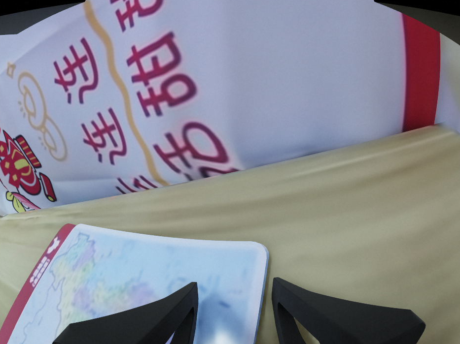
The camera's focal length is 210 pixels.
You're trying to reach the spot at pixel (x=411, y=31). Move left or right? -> right
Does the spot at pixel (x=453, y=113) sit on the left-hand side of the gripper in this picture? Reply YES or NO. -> NO
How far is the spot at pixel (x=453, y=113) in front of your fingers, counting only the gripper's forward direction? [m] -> 0.053 m
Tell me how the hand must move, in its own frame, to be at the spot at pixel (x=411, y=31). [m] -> right by 0.177 m, up by 0.194 m and forward by 0.038 m
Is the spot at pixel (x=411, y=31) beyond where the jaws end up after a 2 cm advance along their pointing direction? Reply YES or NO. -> YES
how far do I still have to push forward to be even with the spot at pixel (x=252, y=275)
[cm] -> 1.0 cm
